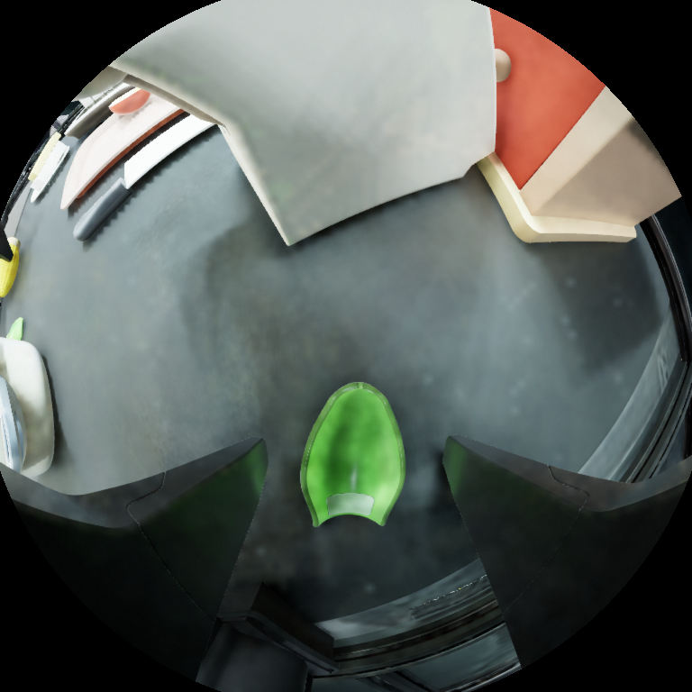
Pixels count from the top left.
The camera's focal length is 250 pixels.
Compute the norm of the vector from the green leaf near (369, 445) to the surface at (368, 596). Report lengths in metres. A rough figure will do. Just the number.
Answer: 0.08
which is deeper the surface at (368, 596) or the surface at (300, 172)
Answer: surface at (368, 596)
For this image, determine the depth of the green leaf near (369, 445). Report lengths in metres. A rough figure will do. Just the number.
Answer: 0.08
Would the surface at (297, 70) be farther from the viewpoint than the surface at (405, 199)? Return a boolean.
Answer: False
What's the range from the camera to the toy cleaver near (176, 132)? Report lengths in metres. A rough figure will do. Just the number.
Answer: 0.10
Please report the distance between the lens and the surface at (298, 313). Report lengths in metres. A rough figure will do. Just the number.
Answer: 0.09
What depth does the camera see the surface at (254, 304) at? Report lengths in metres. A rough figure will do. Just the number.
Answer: 0.09
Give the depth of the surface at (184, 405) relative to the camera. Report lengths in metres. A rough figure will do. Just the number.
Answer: 0.09
